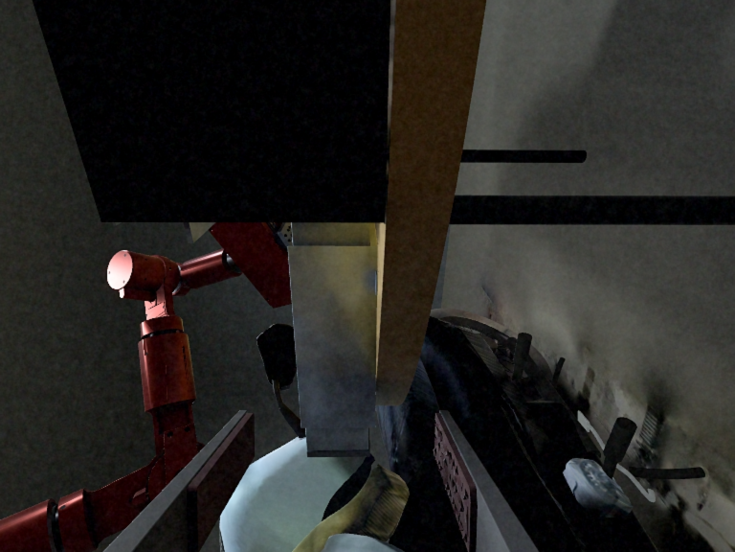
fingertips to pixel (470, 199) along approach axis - 34.2 cm
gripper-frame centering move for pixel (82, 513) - Left: 26.1 cm / down: 16.5 cm
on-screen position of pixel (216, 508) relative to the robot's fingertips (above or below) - Below
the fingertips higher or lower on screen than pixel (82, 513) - Higher
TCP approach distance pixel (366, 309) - 4.5 cm
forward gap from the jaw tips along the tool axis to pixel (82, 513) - 19.1 cm
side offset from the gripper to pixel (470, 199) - Right: 14.6 cm
